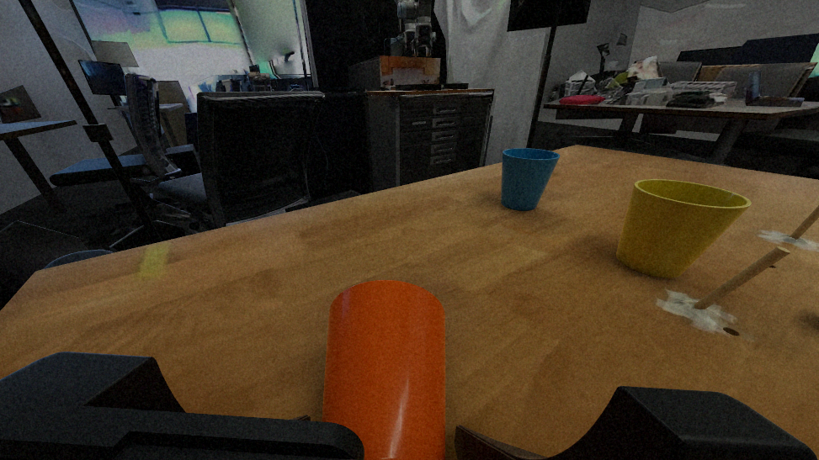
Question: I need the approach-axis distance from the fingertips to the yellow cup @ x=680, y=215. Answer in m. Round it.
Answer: About 0.13 meters.

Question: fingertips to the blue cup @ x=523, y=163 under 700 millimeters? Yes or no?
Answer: Yes.

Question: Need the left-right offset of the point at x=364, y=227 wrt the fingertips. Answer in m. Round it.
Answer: Left: 0.04 meters.

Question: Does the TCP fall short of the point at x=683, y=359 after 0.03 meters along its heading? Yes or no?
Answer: Yes.

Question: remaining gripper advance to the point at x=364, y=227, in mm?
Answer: About 264 millimeters.

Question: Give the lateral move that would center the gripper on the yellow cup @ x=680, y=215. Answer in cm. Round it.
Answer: Right: 25 centimeters.

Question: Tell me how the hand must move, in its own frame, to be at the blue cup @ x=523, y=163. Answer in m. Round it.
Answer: Right: 0.18 meters, up: 0.14 meters and forward: 0.29 meters.

